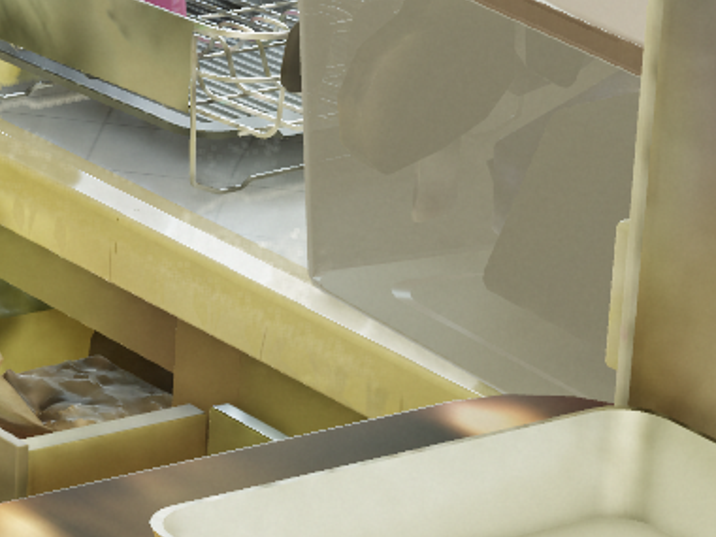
Measure the straight-line distance from point (134, 326) to the dish drying rack at (144, 65). Use m. Leave out the unit.
0.19
From point (183, 259), how far is point (298, 519) in m? Leave out the unit.
0.95
Depth-wise, which is further back, point (298, 519) or the dish drying rack at (144, 65)?
dish drying rack at (144, 65)
For this image, is point (134, 326) less than 1 m away from the camera? Yes or no?
No.
